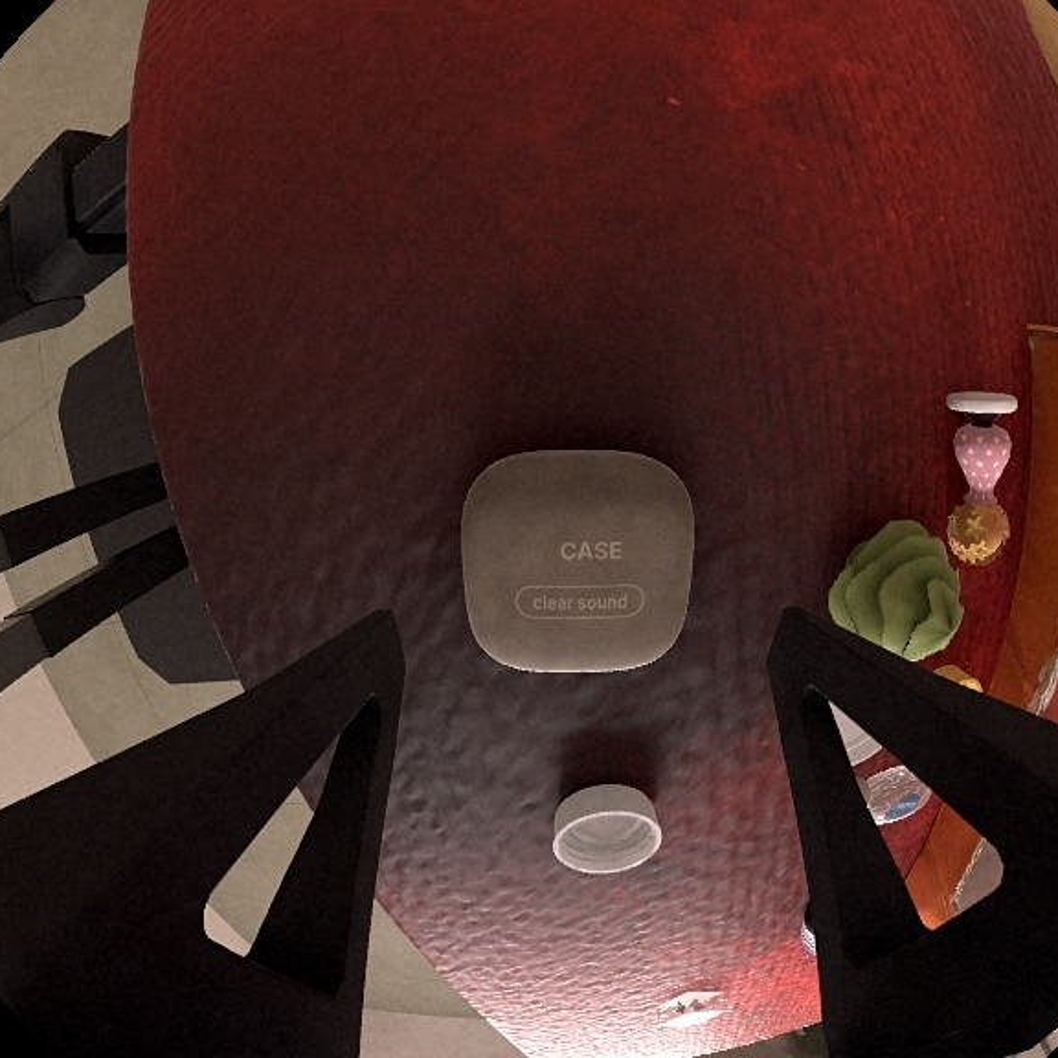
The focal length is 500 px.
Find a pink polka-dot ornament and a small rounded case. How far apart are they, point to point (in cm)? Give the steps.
Pink polka-dot ornament: at (979, 537), depth ~ 10.3 cm
Small rounded case: at (561, 528), depth ~ 9.6 cm
Difference in the image plane ~ 11.8 cm
Depth difference = 10.3 - 9.6 = 0.7 cm
Total distance = sqrt(difference in the image plane**2 + depth difference**2) = sqrt(11.8**2 + 0.7**2) = 11.8 cm
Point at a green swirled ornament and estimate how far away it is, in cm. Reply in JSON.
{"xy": [878, 583], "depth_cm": 10.5}
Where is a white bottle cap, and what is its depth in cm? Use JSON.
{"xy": [601, 831], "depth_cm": 15.0}
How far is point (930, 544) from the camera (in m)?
0.102
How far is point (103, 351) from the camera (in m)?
0.535
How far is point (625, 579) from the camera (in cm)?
9.9
